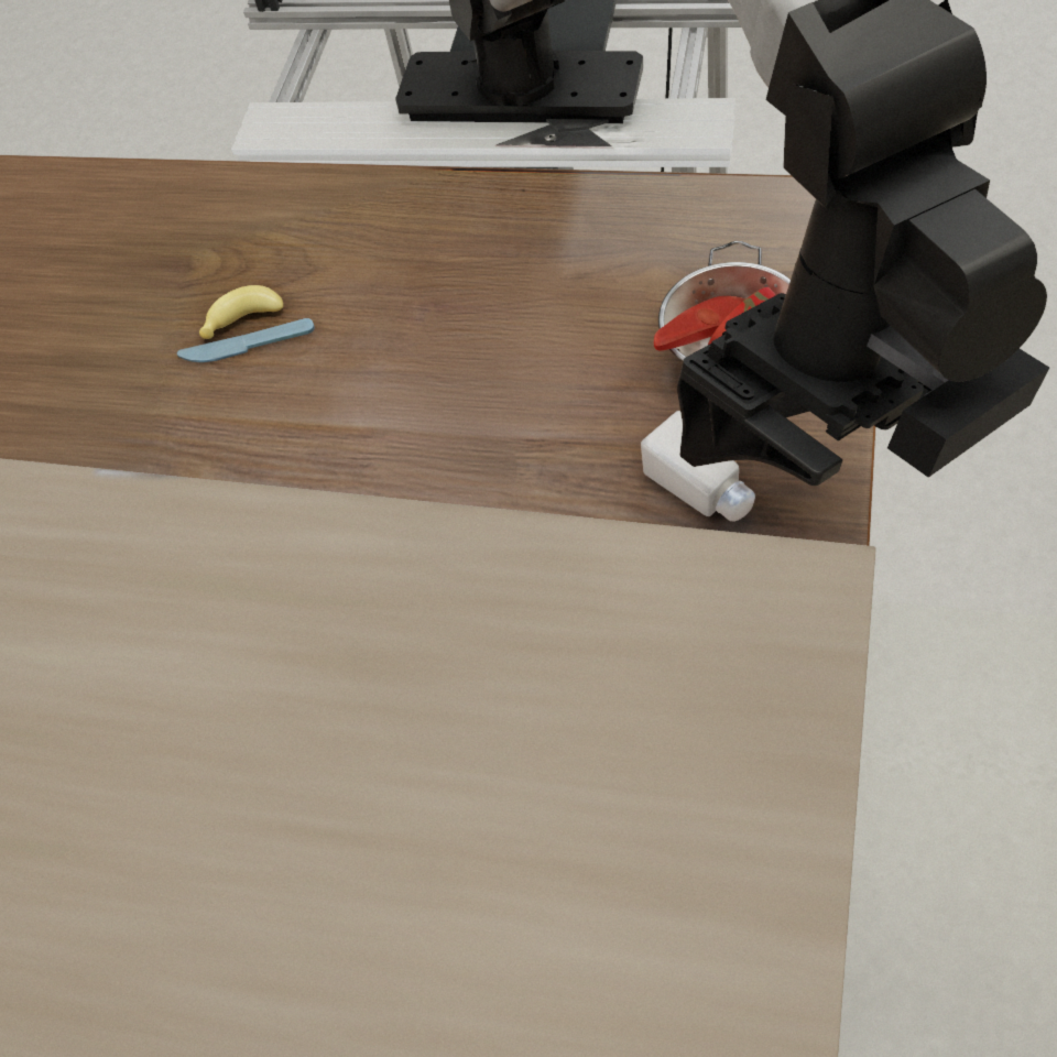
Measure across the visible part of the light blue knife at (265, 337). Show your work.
Actual size ≈ 10.1 cm
Opposite edges: (183, 358), (314, 326)
Size in pixels = √((314 - 183)² + (358 - 326)²) = 135 px
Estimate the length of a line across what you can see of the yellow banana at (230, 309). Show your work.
Actual size ≈ 5.6 cm
Opposite edges: (205, 320), (275, 292)
Size in pixels = √((275 - 205)² + (320 - 292)²) = 75 px
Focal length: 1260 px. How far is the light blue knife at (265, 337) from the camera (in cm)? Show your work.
Distance from the camera = focal length × actual size / size in pixels = 1260 × 10.1 / 135 = 94.3 cm
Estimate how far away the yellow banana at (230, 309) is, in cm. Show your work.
Distance from the camera = focal length × actual size / size in pixels = 1260 × 5.6 / 75 = 94.1 cm
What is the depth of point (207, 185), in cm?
104.7
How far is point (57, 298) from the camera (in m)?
0.997
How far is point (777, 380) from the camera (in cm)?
66.0
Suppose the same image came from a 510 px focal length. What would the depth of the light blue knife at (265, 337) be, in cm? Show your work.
Distance from the camera = focal length × actual size / size in pixels = 510 × 10.1 / 135 = 38.2 cm
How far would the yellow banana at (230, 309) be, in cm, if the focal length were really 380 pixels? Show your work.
Distance from the camera = focal length × actual size / size in pixels = 380 × 5.6 / 75 = 28.4 cm
